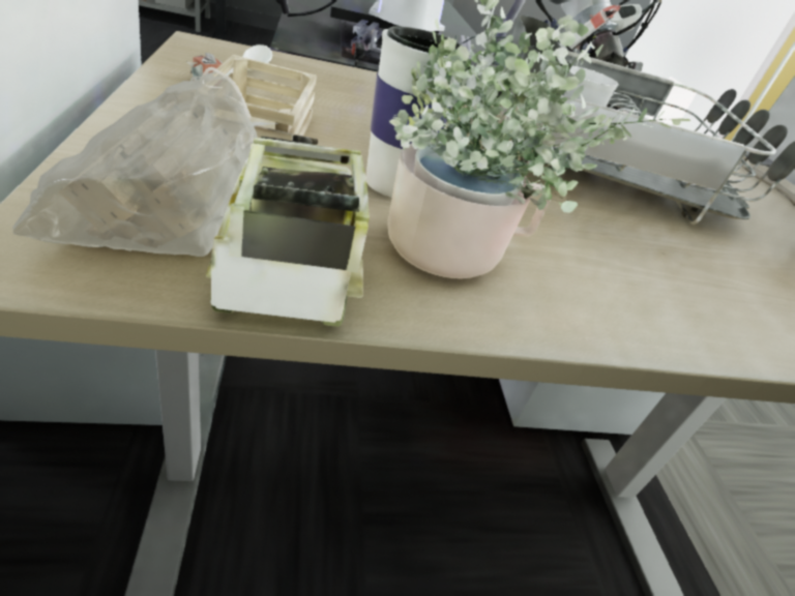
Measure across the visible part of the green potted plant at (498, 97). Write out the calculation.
Real size ≈ 14.8 cm
Endpoints: (448, 38), (573, 187)
Size in pixels = √((573 − 448)² + (187 − 38)²) = 194 px
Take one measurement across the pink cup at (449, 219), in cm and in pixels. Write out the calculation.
Real size ≈ 11.5 cm
Endpoints: (392, 196), (508, 244)
Size in pixels = √((508 − 392)² + (244 − 196)²) = 126 px
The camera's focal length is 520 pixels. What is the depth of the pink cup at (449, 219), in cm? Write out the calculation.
Depth = focal length × real size ÷ size in pixels = 520 × 11.5 ÷ 126 = 47.5 cm
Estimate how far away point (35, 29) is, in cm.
58.5
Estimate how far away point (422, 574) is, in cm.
103.4
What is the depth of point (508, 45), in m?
0.36
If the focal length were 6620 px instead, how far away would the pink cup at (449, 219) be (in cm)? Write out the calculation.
Depth = focal length × real size ÷ size in pixels = 6620 × 11.5 ÷ 126 = 604.2 cm
